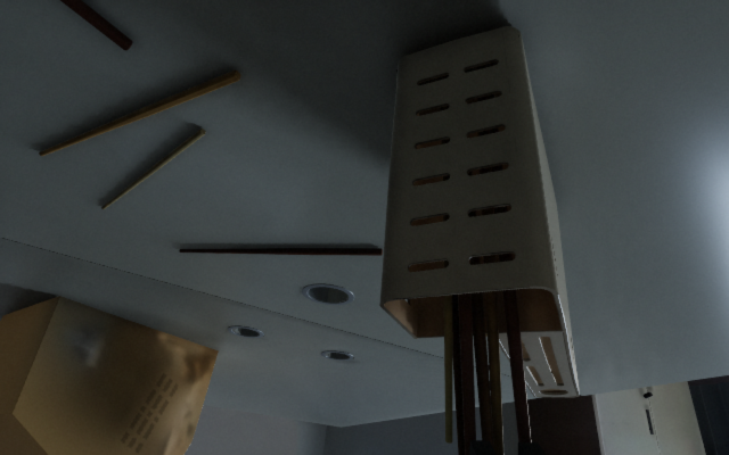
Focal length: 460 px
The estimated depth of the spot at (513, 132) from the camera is 0.219 m.
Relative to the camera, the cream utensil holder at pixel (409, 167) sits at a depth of 0.234 m.
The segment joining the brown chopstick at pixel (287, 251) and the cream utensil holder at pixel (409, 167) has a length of 0.322 m.
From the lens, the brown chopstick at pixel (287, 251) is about 0.530 m away.
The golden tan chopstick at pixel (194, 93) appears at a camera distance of 0.326 m.
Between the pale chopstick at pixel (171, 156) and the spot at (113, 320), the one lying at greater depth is the spot at (113, 320).
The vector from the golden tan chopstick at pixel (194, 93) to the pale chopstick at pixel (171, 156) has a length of 0.089 m.
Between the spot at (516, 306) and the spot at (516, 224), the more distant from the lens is the spot at (516, 306).
